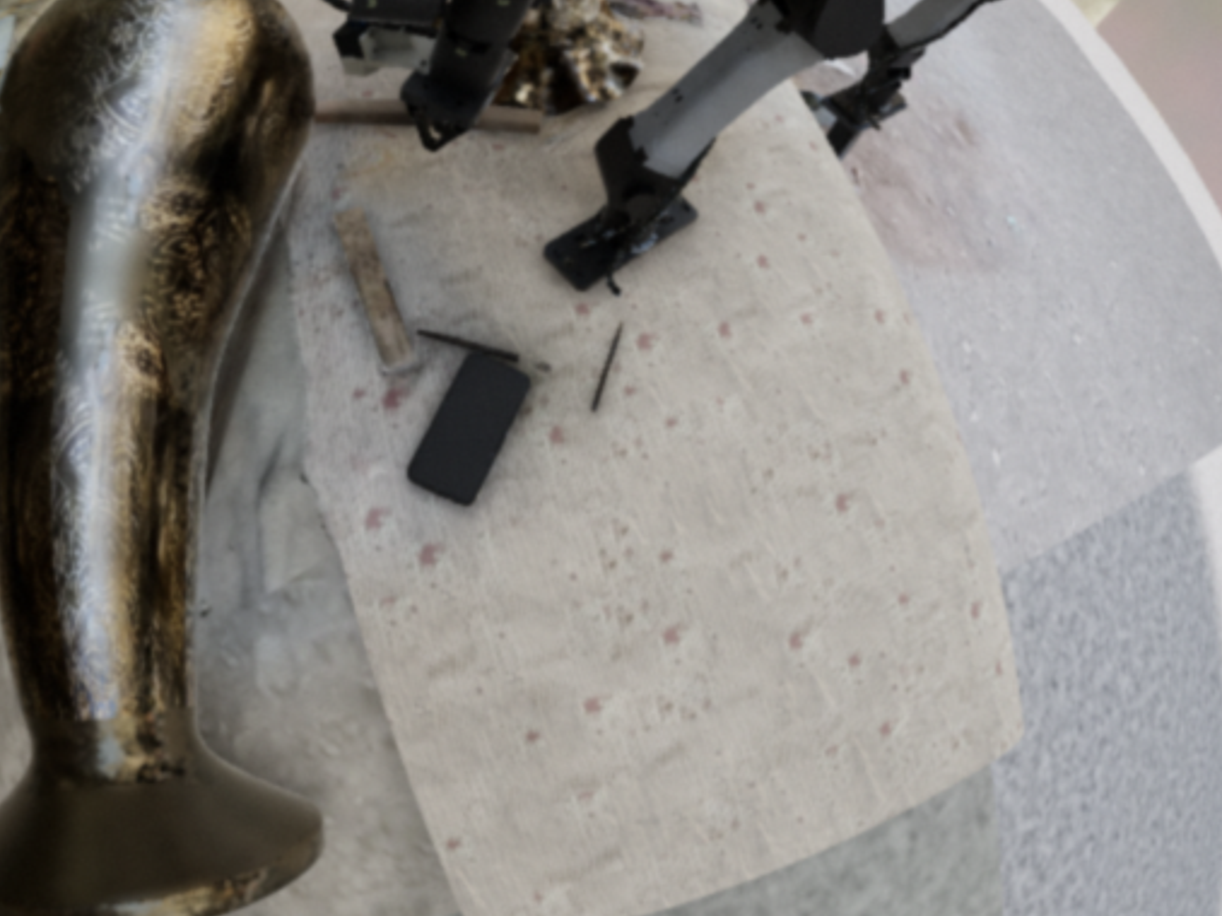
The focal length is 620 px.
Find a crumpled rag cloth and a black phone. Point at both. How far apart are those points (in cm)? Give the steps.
Crumpled rag cloth: pixel (639, 6), depth ≈ 82.0 cm
Black phone: pixel (463, 442), depth ≈ 58.8 cm
Difference across the image ≈ 79.5 cm
Depth difference = 82.0 - 58.8 = 23.2 cm
Straight-line distance = √(difference across the image² + depth difference²) = √(79.5² + 23.2²) = 82.8 cm
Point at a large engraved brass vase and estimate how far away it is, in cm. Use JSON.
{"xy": [153, 198], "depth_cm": 35.3}
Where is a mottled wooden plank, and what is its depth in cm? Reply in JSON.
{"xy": [357, 237], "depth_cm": 62.5}
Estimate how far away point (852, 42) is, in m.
0.365
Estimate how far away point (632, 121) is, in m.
0.521
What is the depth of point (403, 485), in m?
0.579
